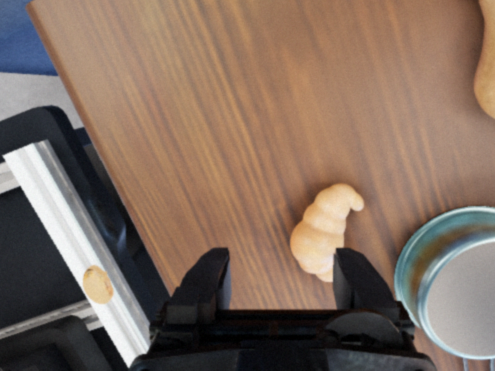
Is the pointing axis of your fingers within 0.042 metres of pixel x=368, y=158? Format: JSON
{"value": false}
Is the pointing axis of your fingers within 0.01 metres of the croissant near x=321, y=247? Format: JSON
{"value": false}
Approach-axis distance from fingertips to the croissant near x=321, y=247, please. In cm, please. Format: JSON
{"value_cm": 3.0}
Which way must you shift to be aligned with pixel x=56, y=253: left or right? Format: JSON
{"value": "left"}
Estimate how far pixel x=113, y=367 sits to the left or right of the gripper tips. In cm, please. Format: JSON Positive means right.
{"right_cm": -15.4}
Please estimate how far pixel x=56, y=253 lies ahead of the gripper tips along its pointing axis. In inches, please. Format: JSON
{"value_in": 4.5}
